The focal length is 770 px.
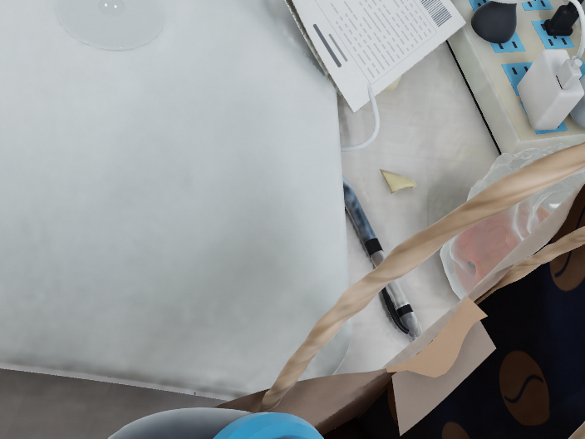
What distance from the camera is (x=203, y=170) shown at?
474 millimetres

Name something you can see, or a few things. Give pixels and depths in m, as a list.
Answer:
- white paper (377, 32): 0.570 m
- pen (373, 241): 0.531 m
- white charger plug (545, 108): 0.571 m
- brown paper bag (527, 432): 0.286 m
- black plug (486, 22): 0.621 m
- wine glass (100, 12): 0.513 m

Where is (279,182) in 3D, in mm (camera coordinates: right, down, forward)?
(-8, -23, 481)

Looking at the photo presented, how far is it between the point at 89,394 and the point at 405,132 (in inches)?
12.10

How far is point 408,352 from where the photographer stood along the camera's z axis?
19.2cm

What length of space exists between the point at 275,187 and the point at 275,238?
0.118 ft

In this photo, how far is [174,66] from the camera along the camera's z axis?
1.672ft

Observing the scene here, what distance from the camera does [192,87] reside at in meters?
0.50

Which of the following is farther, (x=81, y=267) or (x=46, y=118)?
(x=46, y=118)

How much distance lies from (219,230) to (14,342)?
0.13 metres

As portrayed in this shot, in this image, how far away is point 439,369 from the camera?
0.17 meters

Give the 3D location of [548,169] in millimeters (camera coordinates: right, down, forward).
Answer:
(26, -5, 78)

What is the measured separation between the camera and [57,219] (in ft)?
1.43

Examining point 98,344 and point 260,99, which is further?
point 260,99

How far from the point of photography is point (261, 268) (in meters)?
0.45

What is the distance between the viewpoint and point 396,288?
0.52 m

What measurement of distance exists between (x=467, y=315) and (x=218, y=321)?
267mm

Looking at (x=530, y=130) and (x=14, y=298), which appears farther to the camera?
(x=530, y=130)
